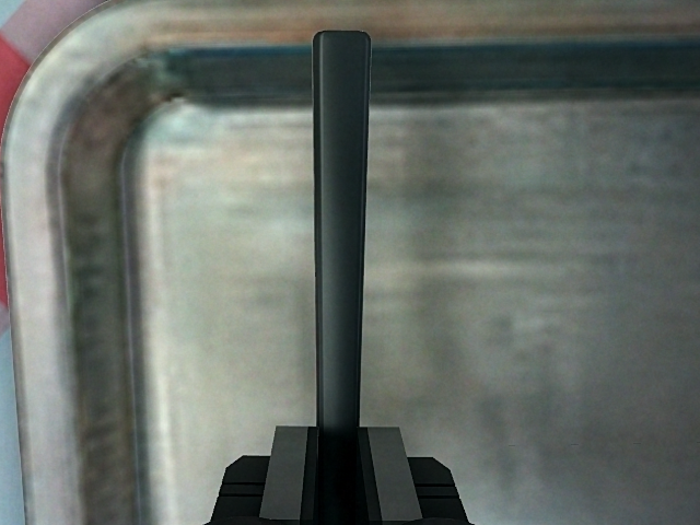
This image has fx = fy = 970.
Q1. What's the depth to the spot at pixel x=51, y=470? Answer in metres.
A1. about 0.183 metres

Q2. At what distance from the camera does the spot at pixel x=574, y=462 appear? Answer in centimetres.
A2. about 20.1 centimetres

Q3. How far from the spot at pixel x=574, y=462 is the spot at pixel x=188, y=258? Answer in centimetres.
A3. about 8.9 centimetres

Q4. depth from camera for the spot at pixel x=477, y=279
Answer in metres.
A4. about 0.194 metres

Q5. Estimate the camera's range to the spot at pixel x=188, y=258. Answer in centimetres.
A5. about 19.1 centimetres

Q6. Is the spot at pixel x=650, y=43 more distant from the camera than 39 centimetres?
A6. no

